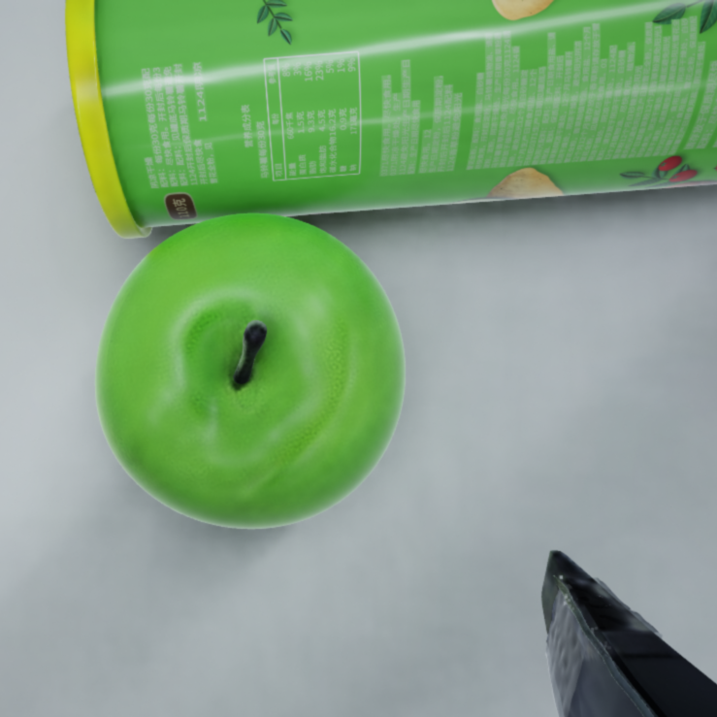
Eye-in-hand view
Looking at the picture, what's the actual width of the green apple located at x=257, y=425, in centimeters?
7.3 cm
